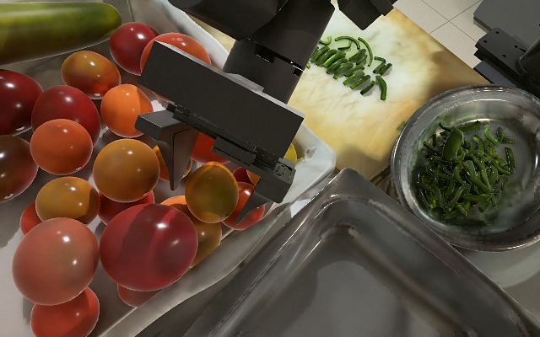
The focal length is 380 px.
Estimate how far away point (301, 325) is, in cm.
41.5
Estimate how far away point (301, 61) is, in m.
0.276
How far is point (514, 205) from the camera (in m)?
0.521
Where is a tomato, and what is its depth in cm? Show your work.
Location: (133, 181)
Endpoints: (126, 139), (126, 201)
Size in the image = 201 − 139 = 62 px
Physical size ≈ 5.8 cm
Distance from the camera = focal length × physical size / size in the image = 380 × 5.8 / 62 = 35.5 cm
